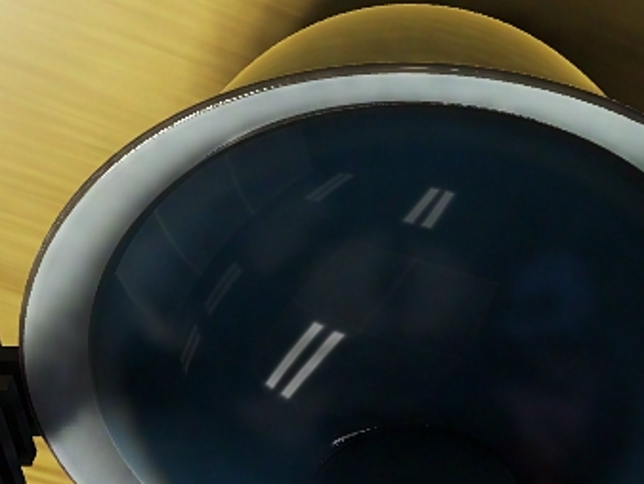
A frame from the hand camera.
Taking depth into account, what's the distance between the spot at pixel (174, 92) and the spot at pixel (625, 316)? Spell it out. Seventy-six millimetres
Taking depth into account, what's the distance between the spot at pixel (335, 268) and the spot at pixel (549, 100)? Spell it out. Twenty-four millimetres
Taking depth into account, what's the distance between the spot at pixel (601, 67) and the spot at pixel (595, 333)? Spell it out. Fifty-seven millimetres
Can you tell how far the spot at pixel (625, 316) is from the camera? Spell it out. Ninety-five millimetres
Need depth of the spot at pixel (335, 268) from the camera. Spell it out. Ninety-three millimetres
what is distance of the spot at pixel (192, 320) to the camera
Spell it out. One hundred millimetres
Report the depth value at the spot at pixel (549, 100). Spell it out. Eighty-seven millimetres
